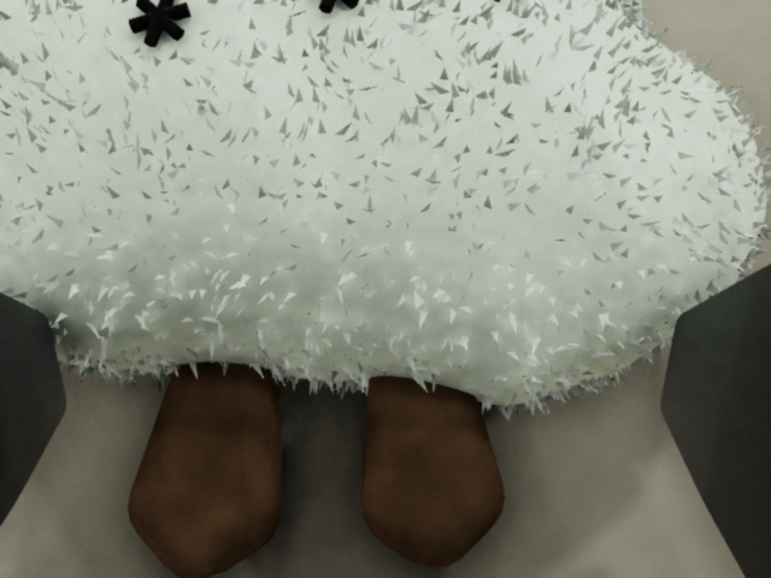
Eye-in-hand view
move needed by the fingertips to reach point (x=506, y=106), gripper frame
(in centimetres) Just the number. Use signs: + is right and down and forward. +1.4, -2.4, +0.7
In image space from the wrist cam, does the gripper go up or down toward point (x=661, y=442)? down
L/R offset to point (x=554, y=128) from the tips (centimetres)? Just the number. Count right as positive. +1.9
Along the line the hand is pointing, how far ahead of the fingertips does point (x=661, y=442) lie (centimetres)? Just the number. 1.2
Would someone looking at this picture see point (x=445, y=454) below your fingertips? yes
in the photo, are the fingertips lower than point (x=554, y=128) yes
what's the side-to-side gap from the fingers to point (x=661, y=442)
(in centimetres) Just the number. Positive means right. +3.7
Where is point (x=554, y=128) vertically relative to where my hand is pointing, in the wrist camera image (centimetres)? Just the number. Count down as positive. -2.2
